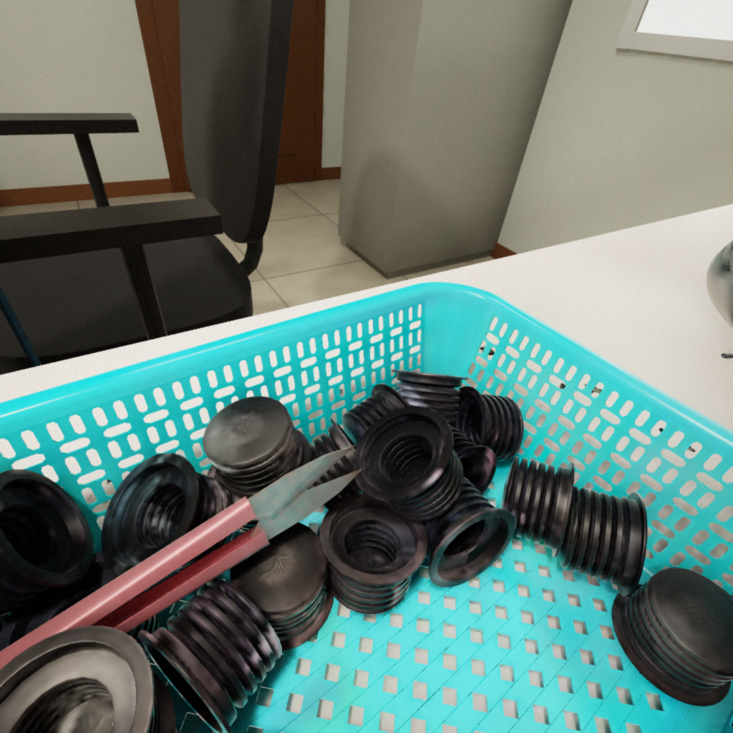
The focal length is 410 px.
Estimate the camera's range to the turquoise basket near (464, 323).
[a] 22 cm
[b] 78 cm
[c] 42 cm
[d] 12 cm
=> a
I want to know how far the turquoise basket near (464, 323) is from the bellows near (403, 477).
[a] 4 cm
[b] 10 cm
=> b
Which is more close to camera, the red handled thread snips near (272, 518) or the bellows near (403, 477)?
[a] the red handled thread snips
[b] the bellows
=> a
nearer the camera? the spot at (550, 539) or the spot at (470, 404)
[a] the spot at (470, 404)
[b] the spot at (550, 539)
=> b
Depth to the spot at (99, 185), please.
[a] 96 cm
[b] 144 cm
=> a
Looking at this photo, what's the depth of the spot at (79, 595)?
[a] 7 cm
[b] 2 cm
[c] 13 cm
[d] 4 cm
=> c
